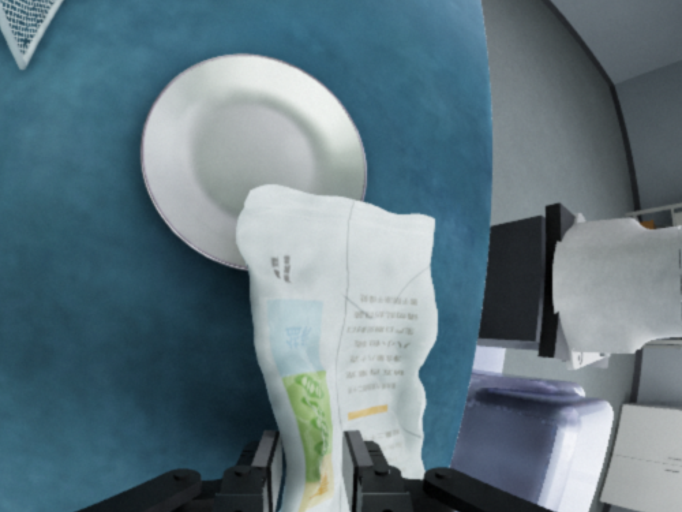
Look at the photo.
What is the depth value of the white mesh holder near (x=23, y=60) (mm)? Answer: It's roughly 128 mm from the lens.
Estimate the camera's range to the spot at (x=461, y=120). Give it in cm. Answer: Roughly 31.0 cm.
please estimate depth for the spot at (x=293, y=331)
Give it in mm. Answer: I'd estimate 143 mm.
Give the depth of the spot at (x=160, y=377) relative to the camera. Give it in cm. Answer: That's 16.1 cm.
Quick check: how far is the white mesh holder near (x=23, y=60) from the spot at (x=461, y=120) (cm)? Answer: Approximately 34.2 cm.
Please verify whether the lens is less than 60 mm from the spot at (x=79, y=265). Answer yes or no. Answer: no
